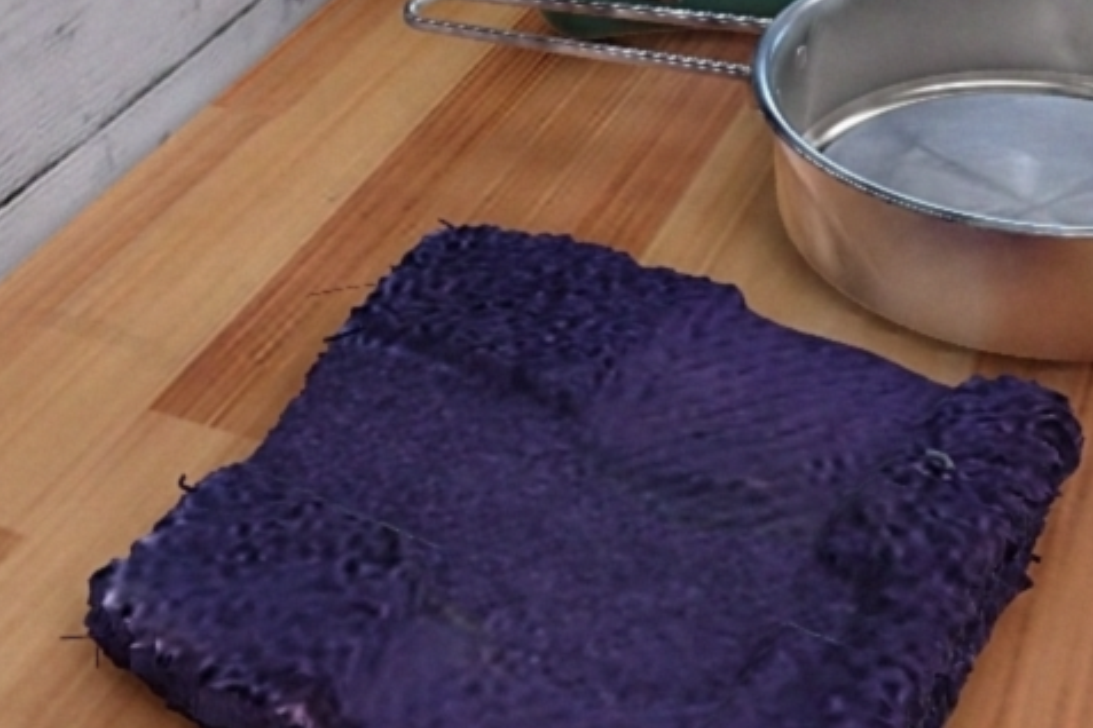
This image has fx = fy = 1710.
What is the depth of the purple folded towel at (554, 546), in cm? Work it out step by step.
Real size ≈ 10.2 cm
Edges: (254, 451), (966, 677)
Apparent size = √((966 - 254)² + (677 - 451)²) = 747 px
Distance from the camera = focal length · real size / apparent size = 1710 · 10.2 / 747 = 23.3 cm
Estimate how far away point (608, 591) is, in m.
0.220
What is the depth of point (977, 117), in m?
0.331
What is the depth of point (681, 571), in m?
0.222
